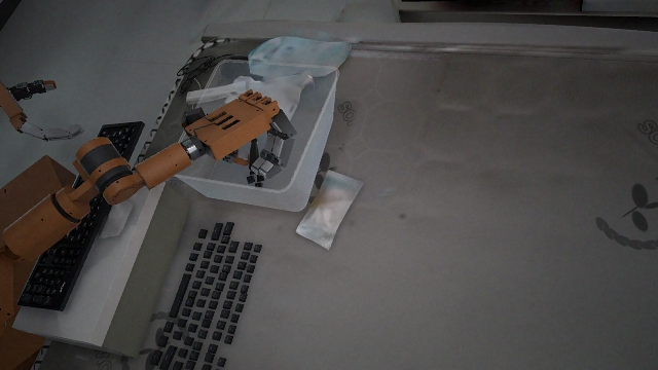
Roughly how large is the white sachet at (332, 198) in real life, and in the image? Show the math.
True size ≈ 15.3 cm
Edge pixels: (312, 240), (345, 175)
Size in pixels = √((345 − 312)² + (240 − 175)²) = 73 px
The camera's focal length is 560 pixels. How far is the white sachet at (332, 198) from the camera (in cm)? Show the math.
Distance from the camera = focal length × true size ÷ size in pixels = 560 × 15.3 ÷ 73 = 117.4 cm
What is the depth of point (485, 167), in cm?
107.7
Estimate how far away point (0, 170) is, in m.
2.21
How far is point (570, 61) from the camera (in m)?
1.13
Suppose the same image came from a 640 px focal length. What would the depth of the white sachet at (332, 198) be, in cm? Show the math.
Distance from the camera = focal length × true size ÷ size in pixels = 640 × 15.3 ÷ 73 = 134.1 cm
